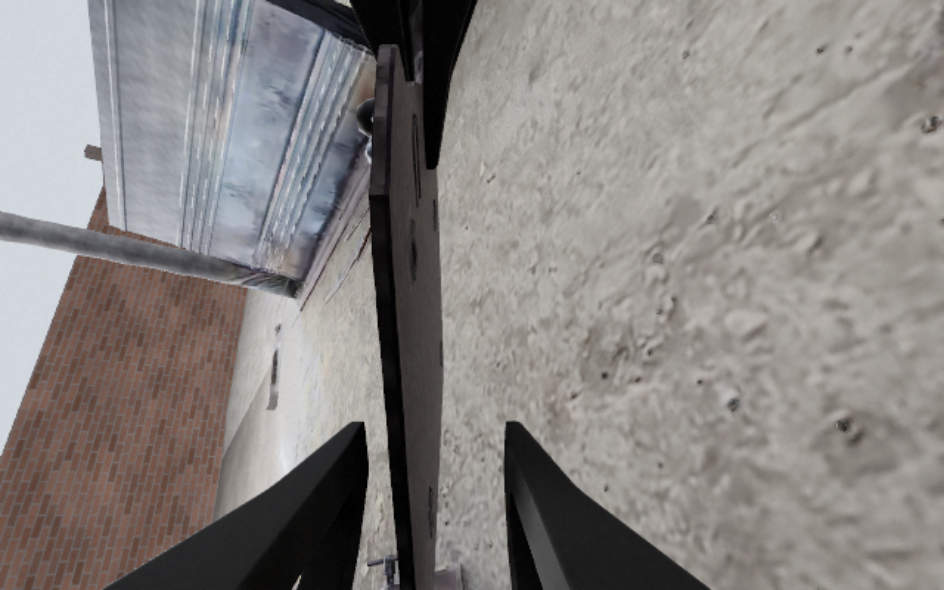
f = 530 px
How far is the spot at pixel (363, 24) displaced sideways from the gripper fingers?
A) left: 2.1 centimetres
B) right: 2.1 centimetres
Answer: A
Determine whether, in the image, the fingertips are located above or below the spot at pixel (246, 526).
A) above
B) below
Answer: A
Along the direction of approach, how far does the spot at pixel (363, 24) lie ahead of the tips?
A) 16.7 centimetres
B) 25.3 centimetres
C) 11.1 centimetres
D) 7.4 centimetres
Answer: D
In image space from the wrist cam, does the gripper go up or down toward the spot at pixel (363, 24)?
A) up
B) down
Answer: A
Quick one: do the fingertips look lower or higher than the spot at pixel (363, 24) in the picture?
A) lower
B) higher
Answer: A
